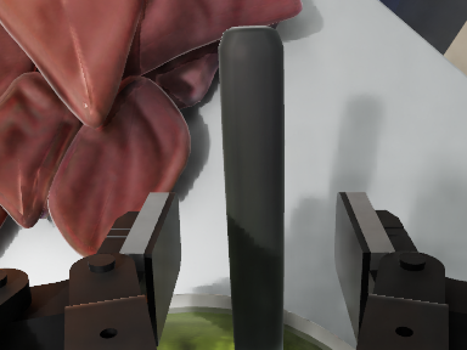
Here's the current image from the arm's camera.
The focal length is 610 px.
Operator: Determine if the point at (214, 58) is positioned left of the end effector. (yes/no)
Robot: Yes.
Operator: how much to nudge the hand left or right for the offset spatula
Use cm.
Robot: It's 0.3 cm to the left.
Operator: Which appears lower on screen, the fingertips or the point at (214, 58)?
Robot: The fingertips are lower in the photo.
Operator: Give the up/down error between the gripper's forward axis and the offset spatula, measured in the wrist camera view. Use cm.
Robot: Offset is 1.2 cm up.
